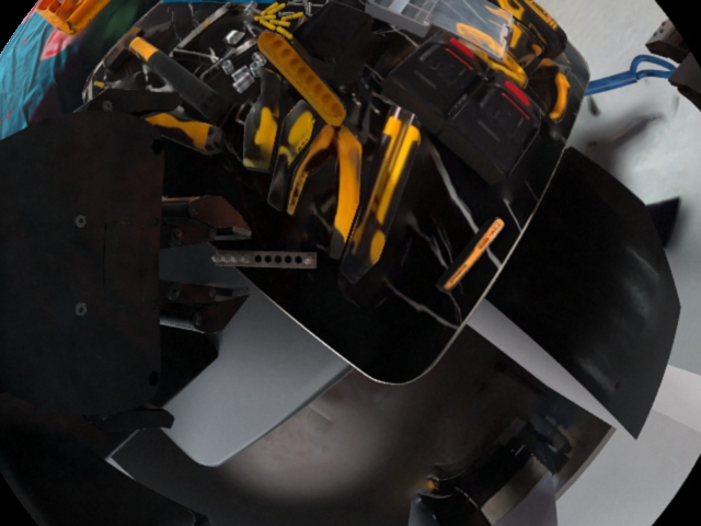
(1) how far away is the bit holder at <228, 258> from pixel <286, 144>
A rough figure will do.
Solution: Approximately 10cm
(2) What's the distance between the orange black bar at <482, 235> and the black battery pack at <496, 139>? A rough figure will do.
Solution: Approximately 8cm
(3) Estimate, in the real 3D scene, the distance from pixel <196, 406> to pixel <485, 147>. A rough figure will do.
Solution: Approximately 71cm
